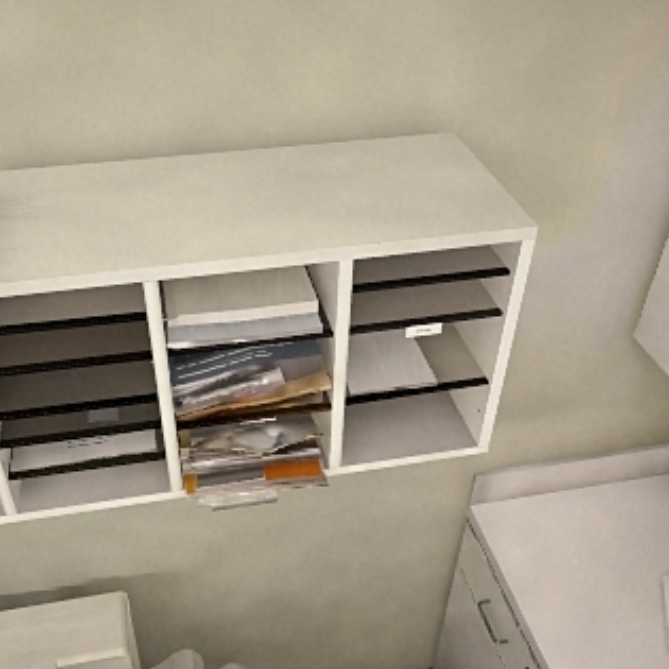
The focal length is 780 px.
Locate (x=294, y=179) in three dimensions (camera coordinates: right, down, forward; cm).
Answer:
(-6.1, -22.3, 112.7)

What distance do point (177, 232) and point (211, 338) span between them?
147 millimetres

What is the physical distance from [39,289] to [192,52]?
1.375ft

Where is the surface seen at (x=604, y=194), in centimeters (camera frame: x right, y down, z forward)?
(47.4, -24.7, 142.5)

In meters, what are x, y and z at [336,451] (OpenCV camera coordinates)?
(0.001, 0.181, 1.203)

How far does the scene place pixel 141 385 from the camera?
1.069 metres

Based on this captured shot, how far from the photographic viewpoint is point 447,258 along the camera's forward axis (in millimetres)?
1112

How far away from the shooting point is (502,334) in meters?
1.139

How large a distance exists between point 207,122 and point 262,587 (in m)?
1.192

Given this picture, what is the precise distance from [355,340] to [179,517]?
2.233 feet

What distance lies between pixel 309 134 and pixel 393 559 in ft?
3.801

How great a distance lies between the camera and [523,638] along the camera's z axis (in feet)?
5.425

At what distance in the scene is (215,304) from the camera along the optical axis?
1.059 m

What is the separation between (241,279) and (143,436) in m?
0.282

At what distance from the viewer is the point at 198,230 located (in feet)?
3.292

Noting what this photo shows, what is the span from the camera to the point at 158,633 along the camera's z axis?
6.270ft

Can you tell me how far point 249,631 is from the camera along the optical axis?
199.8 centimetres

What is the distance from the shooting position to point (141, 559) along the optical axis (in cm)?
172.4
